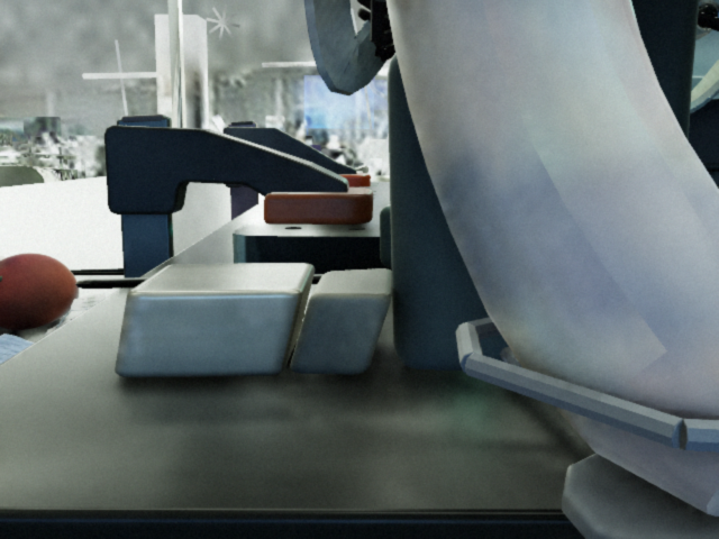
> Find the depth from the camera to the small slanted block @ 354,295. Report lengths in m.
0.126 metres
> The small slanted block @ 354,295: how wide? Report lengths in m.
0.015 metres
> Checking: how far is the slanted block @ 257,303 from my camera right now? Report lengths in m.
0.124 metres
